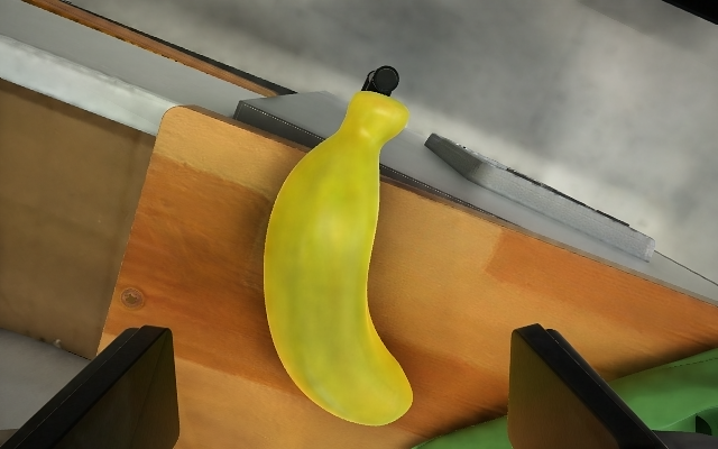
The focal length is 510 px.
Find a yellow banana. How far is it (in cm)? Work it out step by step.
Location: (358, 370)
Edge pixels: (335, 132), (339, 417)
Span in the image = sqrt((339 - 335)^2 + (417 - 132)^2) = 285 px
Real span ≈ 7.5 cm
Depth = focal length * real span / span in the image = 510 * 7.5 / 285 = 13.4 cm
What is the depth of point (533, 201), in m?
0.264
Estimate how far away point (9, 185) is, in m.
0.241
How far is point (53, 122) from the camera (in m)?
0.227
